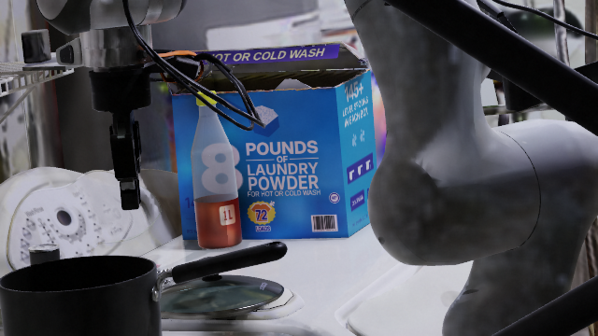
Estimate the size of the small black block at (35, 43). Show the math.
Actual span ≈ 5.1 cm
Opposite edges: (34, 30), (38, 62)
Span in the image = √((38 − 34)² + (62 − 30)²) = 32 px
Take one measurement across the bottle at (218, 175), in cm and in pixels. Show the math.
Actual span ≈ 6.7 cm
Opposite edges: (192, 179), (235, 174)
Span in the image = √((235 − 192)² + (179 − 174)²) = 43 px
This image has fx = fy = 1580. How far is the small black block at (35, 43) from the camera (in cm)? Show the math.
Distance from the camera = focal length × actual span / span in the image = 1580 × 5.1 / 32 = 251.8 cm
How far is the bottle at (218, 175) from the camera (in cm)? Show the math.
Distance from the camera = focal length × actual span / span in the image = 1580 × 6.7 / 43 = 246.2 cm
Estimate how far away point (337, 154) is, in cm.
245.3
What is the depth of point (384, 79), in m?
1.406
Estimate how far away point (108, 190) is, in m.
2.493
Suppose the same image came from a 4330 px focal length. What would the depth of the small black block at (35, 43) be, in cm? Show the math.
Distance from the camera = focal length × actual span / span in the image = 4330 × 5.1 / 32 = 690.1 cm
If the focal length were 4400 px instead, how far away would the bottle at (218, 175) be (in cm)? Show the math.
Distance from the camera = focal length × actual span / span in the image = 4400 × 6.7 / 43 = 685.6 cm
